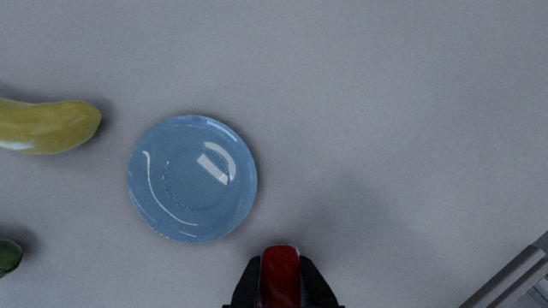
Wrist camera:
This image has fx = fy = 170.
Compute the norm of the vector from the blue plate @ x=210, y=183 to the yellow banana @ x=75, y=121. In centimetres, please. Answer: ~9.0cm
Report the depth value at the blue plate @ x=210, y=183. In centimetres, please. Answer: ~12.7cm
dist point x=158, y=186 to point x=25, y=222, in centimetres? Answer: ~11.3cm
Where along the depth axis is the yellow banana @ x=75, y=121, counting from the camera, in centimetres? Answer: ~10.5cm
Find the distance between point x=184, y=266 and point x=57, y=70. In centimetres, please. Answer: ~17.8cm
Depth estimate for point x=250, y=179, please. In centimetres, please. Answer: ~12.3cm
